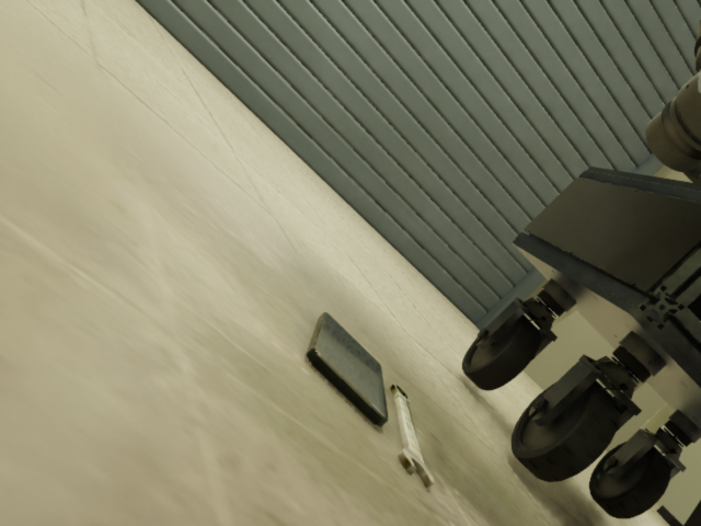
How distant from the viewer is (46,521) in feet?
0.699

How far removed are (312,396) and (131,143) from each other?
0.315m

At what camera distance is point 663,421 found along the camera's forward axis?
75.26 inches

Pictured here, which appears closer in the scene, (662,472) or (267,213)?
(267,213)

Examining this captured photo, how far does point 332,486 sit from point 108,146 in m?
0.344

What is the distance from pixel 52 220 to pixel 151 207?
18.0 centimetres

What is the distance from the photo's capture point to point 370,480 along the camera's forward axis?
1.549 ft

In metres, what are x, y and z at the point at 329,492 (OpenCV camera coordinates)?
(-0.011, 0.117, 0.401)

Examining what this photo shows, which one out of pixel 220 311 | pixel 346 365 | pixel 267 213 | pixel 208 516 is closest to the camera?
pixel 208 516

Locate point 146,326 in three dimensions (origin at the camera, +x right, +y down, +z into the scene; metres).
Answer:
(-0.099, 0.031, 0.382)

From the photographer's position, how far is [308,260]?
0.989m

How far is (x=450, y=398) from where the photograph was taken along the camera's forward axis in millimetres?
1025

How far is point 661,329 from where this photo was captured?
860 mm

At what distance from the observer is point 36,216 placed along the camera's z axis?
38.1 centimetres

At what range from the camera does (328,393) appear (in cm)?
55.2

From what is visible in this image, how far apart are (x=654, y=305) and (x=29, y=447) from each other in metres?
0.754
